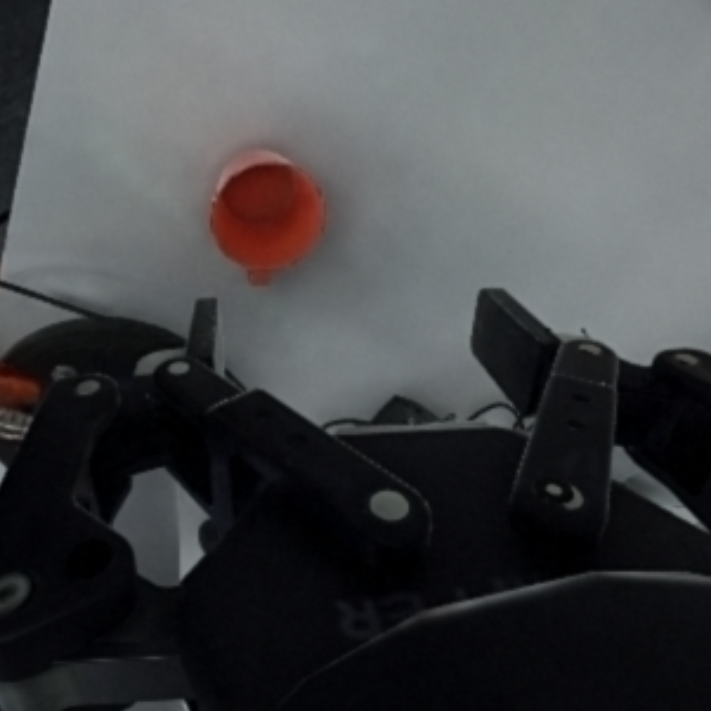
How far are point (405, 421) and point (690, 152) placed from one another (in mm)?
247

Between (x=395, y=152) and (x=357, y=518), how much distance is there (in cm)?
26.9

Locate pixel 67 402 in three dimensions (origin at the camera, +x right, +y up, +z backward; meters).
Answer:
(-0.057, -0.009, -0.098)

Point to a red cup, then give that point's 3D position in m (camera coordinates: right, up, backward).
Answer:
[286, 220], at (-0.044, 0.077, -0.300)

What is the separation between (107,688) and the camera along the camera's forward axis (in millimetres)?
69

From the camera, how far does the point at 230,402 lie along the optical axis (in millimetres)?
95

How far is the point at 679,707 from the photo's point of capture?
38mm

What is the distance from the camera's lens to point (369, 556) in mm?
74

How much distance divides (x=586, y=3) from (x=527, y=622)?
330mm

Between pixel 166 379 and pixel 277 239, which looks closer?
pixel 166 379

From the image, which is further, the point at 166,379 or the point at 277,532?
the point at 166,379

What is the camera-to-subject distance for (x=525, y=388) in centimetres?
14.5

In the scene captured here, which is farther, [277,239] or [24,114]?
[24,114]

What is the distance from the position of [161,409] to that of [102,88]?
0.683ft

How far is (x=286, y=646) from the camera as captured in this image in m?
0.065

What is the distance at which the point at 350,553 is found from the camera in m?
0.078

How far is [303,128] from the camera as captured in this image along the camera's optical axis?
280 millimetres

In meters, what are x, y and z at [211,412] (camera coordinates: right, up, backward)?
(-0.027, -0.010, -0.094)
